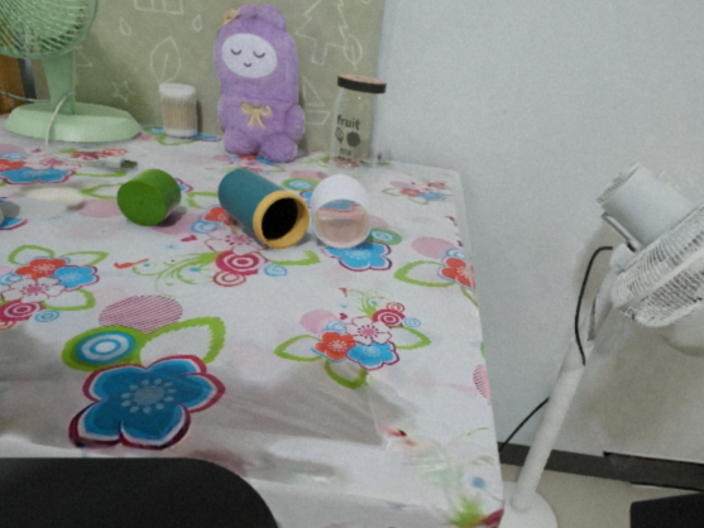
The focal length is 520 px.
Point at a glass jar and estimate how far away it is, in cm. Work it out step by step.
Location: (350, 119)
Edge pixels: (332, 132), (380, 138)
Span in pixels = √((380 - 332)² + (138 - 132)²) = 48 px
Real span ≈ 7.4 cm
Distance = focal length · real span / span in pixels = 520 · 7.4 / 48 = 80.2 cm
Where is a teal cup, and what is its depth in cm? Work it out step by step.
Location: (277, 230)
Edge pixels: (227, 174), (301, 237)
Span in pixels = √((301 - 227)² + (237 - 174)²) = 97 px
Real span ≈ 11.4 cm
Distance = focal length · real span / span in pixels = 520 · 11.4 / 97 = 61.1 cm
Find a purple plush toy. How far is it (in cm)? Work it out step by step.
Location: (262, 78)
Edge pixels: (219, 87), (296, 82)
Span in pixels = √((296 - 219)² + (87 - 82)²) = 77 px
Real span ≈ 12.0 cm
Distance = focal length · real span / span in pixels = 520 · 12.0 / 77 = 81.0 cm
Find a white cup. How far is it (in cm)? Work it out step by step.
Location: (340, 225)
Edge pixels: (337, 174), (344, 248)
Span in pixels = √((344 - 337)² + (248 - 174)²) = 74 px
Real span ≈ 8.9 cm
Distance = focal length · real span / span in pixels = 520 · 8.9 / 74 = 62.5 cm
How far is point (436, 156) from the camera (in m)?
0.986
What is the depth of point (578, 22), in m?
0.867
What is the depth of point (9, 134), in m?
0.765
